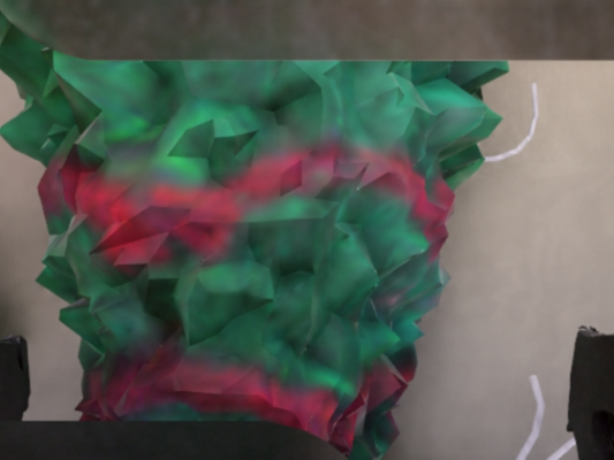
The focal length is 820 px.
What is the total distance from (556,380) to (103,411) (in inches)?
3.48

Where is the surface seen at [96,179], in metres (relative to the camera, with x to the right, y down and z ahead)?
(-0.028, -0.007, 0.110)

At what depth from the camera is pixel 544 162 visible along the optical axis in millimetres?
173

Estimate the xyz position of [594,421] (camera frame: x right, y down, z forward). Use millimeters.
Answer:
(38, 25, 108)

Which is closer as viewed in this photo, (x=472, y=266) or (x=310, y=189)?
(x=310, y=189)

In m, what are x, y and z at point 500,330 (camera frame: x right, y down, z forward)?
(0.039, 0.020, 0.164)

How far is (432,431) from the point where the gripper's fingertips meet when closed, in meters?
0.051

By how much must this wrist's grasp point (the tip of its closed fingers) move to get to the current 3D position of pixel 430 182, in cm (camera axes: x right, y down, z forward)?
(2.1, -2.9, 1.0)

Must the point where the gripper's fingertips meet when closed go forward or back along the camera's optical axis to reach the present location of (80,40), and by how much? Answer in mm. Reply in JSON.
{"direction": "back", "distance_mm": 87}

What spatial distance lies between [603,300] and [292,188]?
0.085 meters

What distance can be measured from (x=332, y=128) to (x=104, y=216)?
33mm

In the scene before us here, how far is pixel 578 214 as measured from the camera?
0.169 metres

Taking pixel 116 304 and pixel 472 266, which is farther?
pixel 472 266

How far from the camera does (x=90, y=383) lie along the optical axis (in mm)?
123

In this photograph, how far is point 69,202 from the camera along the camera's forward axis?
11.7 centimetres

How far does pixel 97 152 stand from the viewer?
0.110 m

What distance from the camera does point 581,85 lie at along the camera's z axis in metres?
0.177

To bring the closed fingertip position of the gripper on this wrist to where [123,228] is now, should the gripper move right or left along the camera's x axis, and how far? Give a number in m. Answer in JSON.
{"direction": "left", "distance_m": 0.022}

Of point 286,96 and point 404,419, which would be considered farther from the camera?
point 404,419

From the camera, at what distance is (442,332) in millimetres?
165

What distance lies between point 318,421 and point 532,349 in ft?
0.214

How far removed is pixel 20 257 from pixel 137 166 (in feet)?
0.278

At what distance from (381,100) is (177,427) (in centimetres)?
8.4

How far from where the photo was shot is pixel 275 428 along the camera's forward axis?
39 millimetres

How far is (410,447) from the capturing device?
160mm
